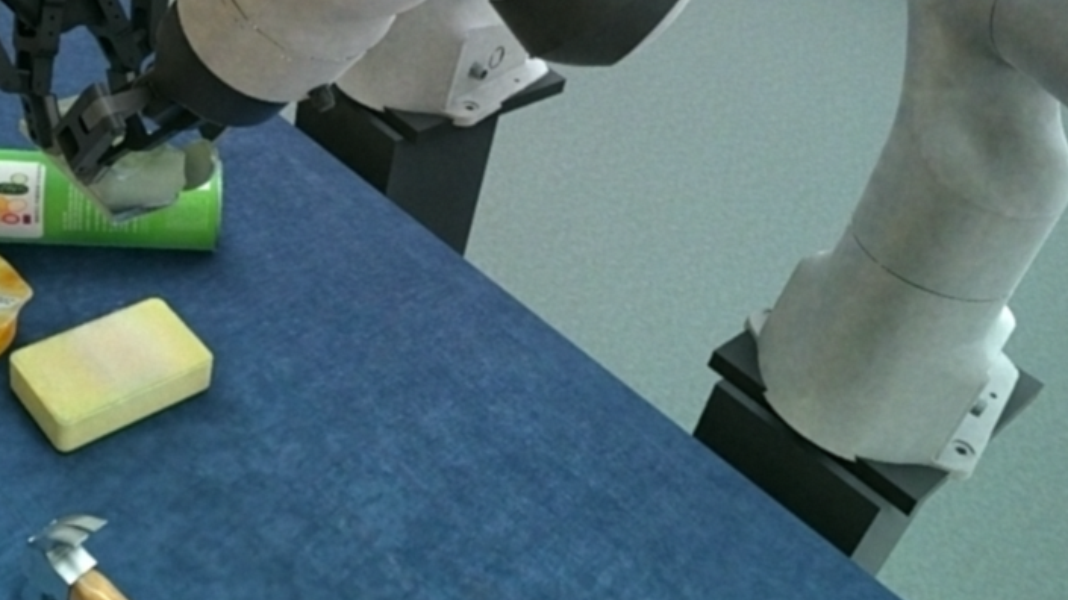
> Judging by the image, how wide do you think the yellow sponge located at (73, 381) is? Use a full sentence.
A gripper closing on the yellow sponge located at (73, 381) needs an opening of about 7.7 centimetres.
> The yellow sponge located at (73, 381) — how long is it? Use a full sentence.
Taking its longest dimension, the yellow sponge located at (73, 381) measures about 11.6 centimetres.
